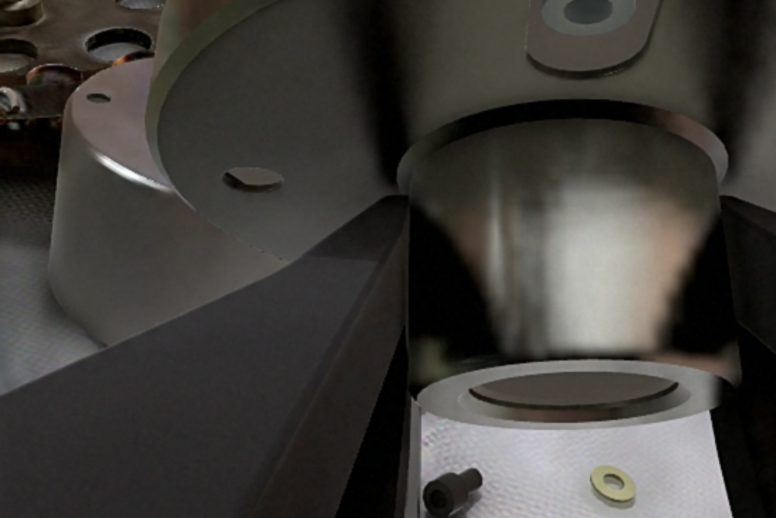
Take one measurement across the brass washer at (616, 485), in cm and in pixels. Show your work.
Actual size ≈ 1.0 cm
Edge pixels: (591, 471), (634, 496)
Size in pixels = sqrt((634 - 591)^2 + (496 - 471)^2) = 50 px
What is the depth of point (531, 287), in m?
0.081
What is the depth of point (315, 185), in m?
0.102
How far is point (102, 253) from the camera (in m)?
0.217
